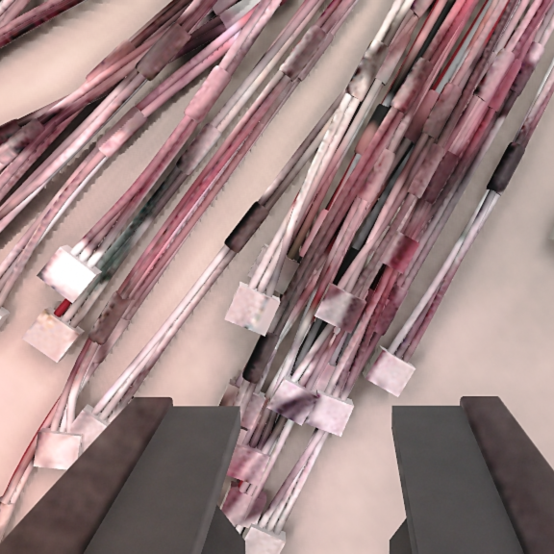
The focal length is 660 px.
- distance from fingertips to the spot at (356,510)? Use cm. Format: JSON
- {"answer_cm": 5.7}
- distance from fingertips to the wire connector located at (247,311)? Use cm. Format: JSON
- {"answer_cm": 4.0}
